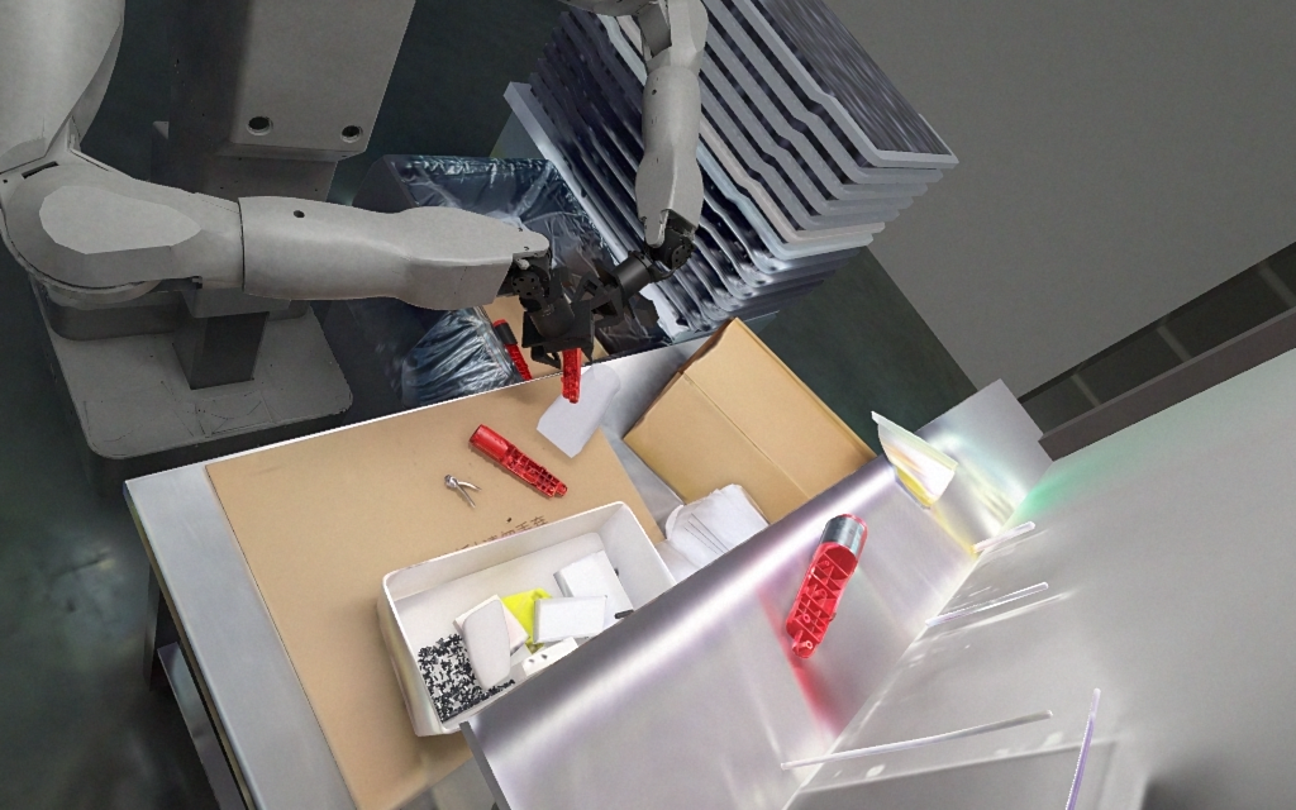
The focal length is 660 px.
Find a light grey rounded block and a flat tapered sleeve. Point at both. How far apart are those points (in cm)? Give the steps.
Light grey rounded block: at (489, 638), depth ≈ 80.9 cm
Flat tapered sleeve: at (572, 437), depth ≈ 106.2 cm
Offset in the image plane ≈ 24.6 cm
Depth offset = 106.2 - 80.9 = 25.3 cm
Distance = √(offset in the image plane² + depth offset²) = √(24.6² + 25.3²) = 35.3 cm
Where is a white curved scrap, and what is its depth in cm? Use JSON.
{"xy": [920, 477], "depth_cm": 82.1}
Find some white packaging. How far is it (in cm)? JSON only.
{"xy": [730, 520], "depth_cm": 109.4}
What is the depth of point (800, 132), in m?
1.287
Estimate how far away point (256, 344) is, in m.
1.370
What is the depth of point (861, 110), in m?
1.270
